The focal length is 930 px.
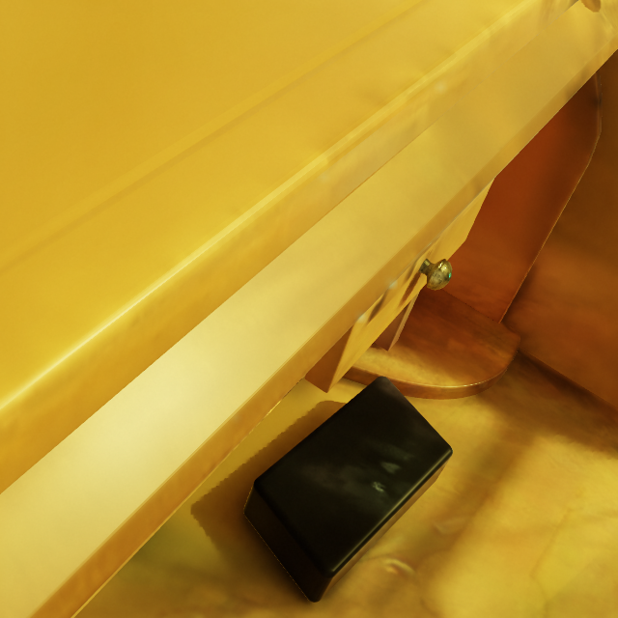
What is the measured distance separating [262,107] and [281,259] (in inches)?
2.04

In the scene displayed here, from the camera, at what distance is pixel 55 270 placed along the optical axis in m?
0.201

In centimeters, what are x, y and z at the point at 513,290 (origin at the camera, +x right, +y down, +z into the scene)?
(17.8, -1.6, 81.6)

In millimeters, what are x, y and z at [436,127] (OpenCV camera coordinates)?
(51, -72, 373)

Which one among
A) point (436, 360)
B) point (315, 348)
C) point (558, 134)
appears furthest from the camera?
point (436, 360)

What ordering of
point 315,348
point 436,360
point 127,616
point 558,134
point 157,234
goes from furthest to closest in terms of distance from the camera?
point 436,360 > point 558,134 > point 127,616 > point 315,348 > point 157,234

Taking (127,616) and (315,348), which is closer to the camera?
(315,348)

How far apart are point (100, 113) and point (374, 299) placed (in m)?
0.120

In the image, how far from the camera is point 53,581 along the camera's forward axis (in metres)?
0.217

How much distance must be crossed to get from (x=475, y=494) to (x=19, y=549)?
21.75 inches

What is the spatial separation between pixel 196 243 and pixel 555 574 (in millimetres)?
557

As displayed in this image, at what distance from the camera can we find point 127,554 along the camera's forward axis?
0.234m

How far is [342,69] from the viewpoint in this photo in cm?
28.9

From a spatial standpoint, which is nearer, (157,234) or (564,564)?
(157,234)

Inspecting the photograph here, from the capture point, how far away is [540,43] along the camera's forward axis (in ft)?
1.485

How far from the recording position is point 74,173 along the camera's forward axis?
0.224 meters

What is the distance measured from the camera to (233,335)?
27.3 cm

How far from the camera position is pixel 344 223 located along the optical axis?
1.048 ft

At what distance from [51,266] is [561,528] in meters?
0.603

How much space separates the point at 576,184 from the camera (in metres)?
0.737

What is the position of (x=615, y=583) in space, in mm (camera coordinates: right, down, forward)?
(229, 205, 696)

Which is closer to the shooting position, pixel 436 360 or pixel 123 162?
pixel 123 162

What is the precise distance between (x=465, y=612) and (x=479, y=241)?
1.036 ft
